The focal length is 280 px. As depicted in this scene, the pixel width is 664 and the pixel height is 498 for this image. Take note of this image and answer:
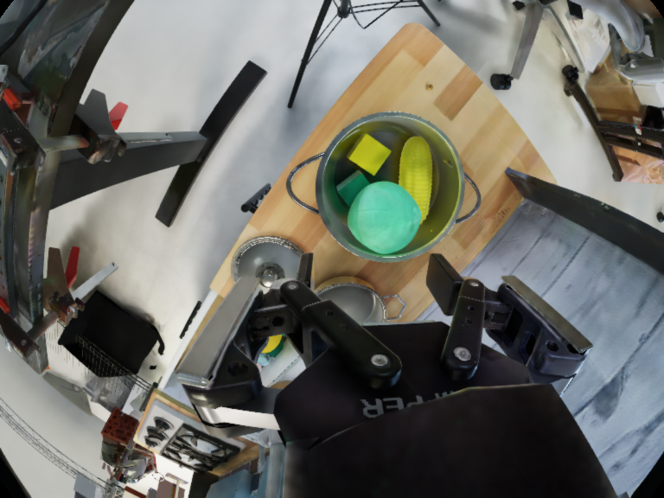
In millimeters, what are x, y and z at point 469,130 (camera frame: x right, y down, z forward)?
(153, -131, 266)

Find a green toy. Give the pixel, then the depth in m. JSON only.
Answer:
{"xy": [392, 221], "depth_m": 0.220}

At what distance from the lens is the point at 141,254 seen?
923mm

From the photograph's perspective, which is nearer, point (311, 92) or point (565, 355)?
point (565, 355)

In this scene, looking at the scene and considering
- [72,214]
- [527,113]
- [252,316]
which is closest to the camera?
[252,316]

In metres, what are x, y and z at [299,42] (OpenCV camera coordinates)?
(-0.097, -0.619, 0.674)

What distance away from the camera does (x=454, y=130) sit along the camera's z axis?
0.871 ft

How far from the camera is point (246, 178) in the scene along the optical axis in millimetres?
836

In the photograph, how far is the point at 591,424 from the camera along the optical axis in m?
0.106

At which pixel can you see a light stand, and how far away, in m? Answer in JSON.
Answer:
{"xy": [344, 7], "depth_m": 0.514}

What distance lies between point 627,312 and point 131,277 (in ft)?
4.476

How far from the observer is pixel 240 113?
29.71 inches

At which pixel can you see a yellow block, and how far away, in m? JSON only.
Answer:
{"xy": [371, 157], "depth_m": 0.246}

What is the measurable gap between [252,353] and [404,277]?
0.257 meters

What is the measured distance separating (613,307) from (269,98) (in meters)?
0.887

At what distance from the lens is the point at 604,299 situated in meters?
0.149

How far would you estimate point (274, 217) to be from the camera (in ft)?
0.981

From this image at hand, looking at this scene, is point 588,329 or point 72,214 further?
point 72,214

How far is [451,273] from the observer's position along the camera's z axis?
13.5 cm

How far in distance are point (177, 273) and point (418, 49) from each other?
104.6 cm
